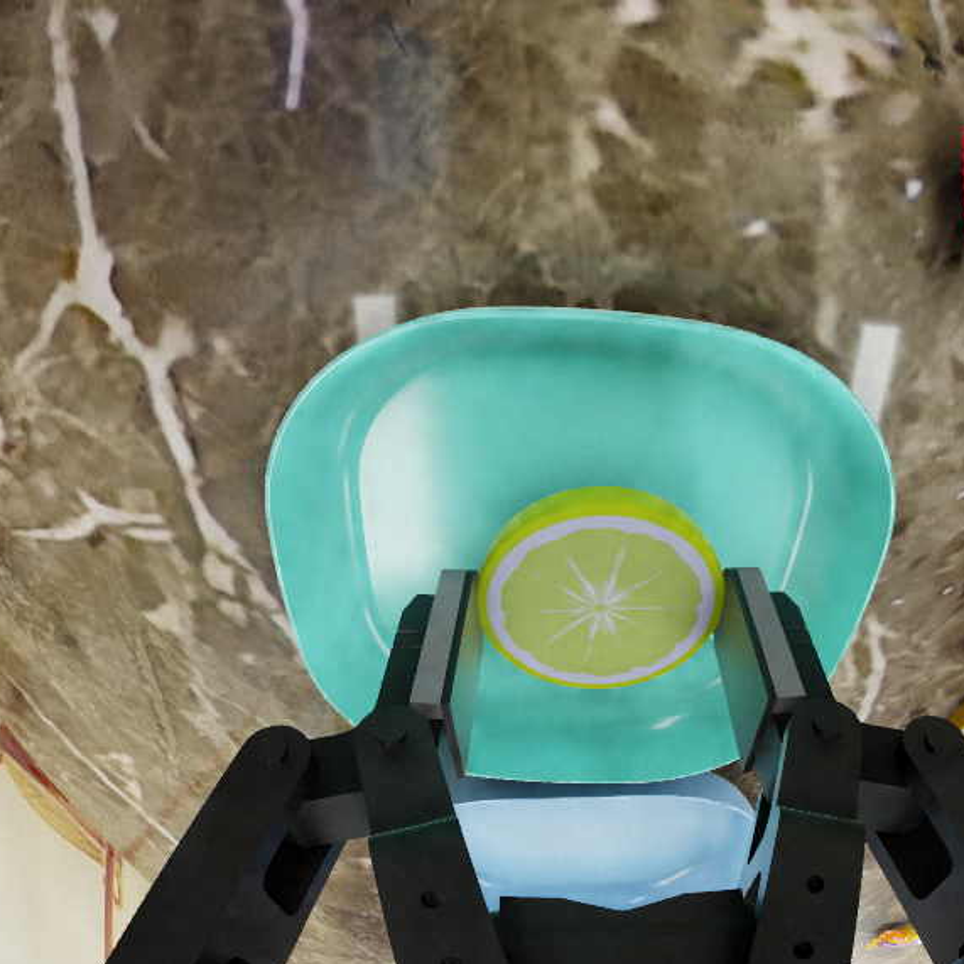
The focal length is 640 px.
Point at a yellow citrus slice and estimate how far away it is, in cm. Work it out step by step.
Location: (618, 623)
Edges: (476, 587), (724, 587)
Apparent size = 724 − 476 = 248 px
Real size ≈ 5.0 cm
Depth = focal length × real size / apparent size = 640 × 5.0 / 248 = 12.9 cm
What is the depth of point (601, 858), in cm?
24.0
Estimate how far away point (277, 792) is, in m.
0.079
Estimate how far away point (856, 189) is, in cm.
11.0
